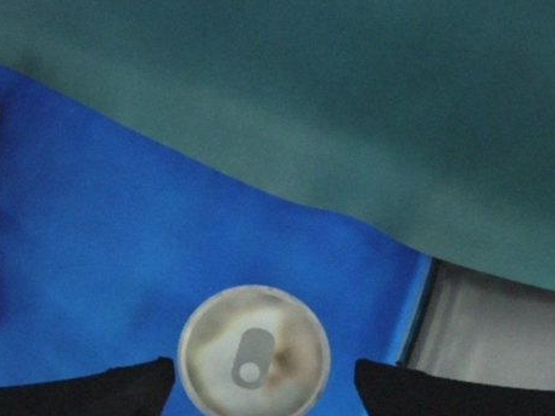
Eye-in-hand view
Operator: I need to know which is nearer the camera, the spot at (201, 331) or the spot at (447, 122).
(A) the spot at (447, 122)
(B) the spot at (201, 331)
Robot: B
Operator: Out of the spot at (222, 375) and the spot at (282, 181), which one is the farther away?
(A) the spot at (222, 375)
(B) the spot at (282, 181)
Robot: B
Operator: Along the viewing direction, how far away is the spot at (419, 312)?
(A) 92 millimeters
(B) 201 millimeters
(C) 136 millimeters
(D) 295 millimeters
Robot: B
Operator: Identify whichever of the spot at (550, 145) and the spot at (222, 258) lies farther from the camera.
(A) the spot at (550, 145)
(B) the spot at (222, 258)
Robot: B
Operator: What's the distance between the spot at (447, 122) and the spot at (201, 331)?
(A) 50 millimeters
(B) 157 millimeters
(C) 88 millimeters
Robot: B
